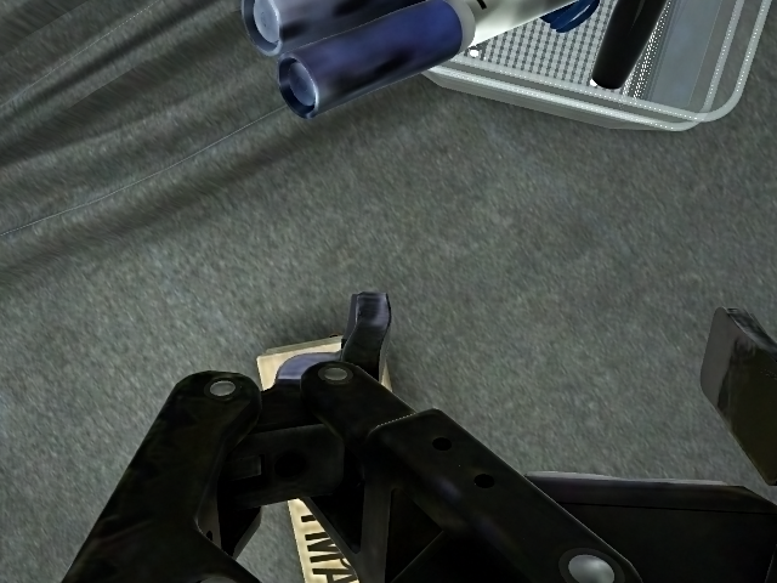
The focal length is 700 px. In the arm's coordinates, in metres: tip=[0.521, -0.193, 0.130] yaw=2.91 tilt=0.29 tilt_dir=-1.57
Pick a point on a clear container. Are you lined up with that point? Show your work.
Clear container: at (579, 106)
Where the gripper would land: (502, 273)
Error right in the picture: about 0.015 m
Error up in the picture: about 0.060 m
Picture right, in the arm's axes = (cos(yaw), sin(yaw)) = (cos(2.91), sin(2.91)) = (-0.973, 0.230)
Picture up, in the arm's axes = (-sin(yaw), cos(yaw)) = (-0.230, -0.973)
Move = error right * picture right + error up * picture up = 0.015 * (-0.973, 0.230) + 0.060 * (-0.230, -0.973) = (-0.028, -0.055) m
New position = tip + move = (0.521, -0.193) + (-0.028, -0.055) = (0.493, -0.248) m
Length of the move = sqrt((-0.028)^2 + (-0.055)^2) = 0.062 m
Lined up (within 0.02 m)? 0.062 >= 0.02, so no
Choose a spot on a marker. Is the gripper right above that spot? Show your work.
Marker: at (344, 58)
Where the gripper would land: (502, 273)
Error right in the picture: about -0.050 m
Error up in the picture: about 0.060 m
Picture right, in the arm's axes = (cos(yaw), sin(yaw)) = (cos(2.91), sin(2.91)) = (-0.973, 0.230)
Picture up, in the arm's axes = (-sin(yaw), cos(yaw)) = (-0.230, -0.973)
Move = error right * picture right + error up * picture up = -0.050 * (-0.973, 0.230) + 0.060 * (-0.230, -0.973) = (0.035, -0.070) m
New position = tip + move = (0.521, -0.193) + (0.035, -0.070) = (0.556, -0.263) m
Length of the move = sqrt(0.035^2 + (-0.070)^2) = 0.078 m
Lined up (within 0.02 m)? 0.078 >= 0.02, so no
